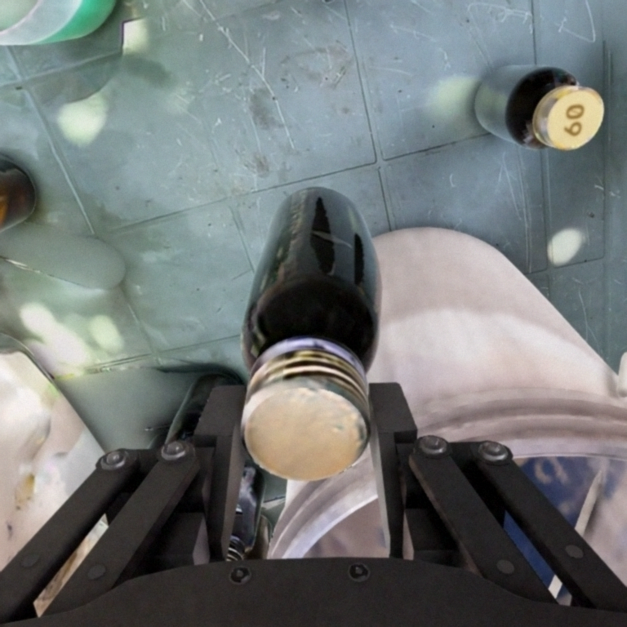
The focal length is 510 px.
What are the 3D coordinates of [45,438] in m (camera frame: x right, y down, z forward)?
(-0.217, 0.101, 0.410)

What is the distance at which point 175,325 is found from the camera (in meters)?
0.423

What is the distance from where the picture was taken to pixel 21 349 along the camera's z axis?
422mm

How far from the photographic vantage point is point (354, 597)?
0.199ft

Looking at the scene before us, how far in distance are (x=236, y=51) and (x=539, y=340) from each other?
256mm

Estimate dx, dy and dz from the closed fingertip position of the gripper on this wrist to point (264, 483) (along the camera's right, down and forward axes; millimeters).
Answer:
(-46, 140, 366)

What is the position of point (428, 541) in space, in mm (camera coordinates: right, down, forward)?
(18, 35, 78)

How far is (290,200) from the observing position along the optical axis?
184 millimetres

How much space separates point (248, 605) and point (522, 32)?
359 millimetres

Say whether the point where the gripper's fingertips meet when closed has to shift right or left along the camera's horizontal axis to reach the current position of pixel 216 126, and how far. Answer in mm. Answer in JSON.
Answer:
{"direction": "left", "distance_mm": 65}

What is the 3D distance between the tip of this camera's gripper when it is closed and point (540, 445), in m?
0.086

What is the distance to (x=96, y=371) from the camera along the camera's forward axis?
44.7 cm

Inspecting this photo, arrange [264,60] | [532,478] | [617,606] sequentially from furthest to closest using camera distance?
[532,478]
[264,60]
[617,606]

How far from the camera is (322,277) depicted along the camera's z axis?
0.129m

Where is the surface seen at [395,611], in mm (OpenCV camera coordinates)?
(10, 35, 59)

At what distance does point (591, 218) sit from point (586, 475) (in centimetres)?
18.1

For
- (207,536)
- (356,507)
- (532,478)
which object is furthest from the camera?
(532,478)

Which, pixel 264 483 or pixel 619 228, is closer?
pixel 619 228

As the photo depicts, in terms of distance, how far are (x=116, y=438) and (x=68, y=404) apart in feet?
0.185

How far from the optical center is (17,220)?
362 mm

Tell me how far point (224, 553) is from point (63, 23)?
0.969 ft

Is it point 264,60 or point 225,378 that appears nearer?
point 264,60

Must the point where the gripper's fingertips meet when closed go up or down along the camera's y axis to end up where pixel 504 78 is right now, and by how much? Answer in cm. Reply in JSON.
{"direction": "up", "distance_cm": 15.7}

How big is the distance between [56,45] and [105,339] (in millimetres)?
221

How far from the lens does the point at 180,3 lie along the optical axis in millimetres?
317

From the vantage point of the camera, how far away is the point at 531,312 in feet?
0.855

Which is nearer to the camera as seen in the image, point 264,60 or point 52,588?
point 264,60
